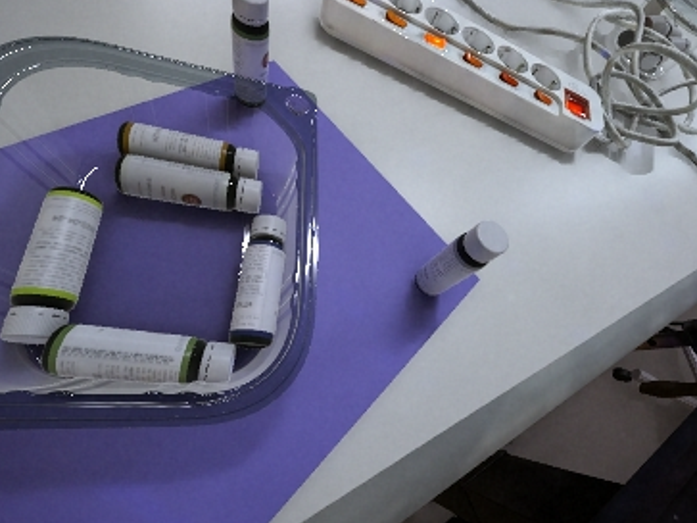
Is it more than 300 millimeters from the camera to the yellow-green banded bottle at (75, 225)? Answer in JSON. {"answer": false}
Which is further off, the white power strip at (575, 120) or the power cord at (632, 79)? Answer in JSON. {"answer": "power cord"}
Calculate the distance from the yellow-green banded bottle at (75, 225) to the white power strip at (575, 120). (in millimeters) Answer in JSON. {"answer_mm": 418}
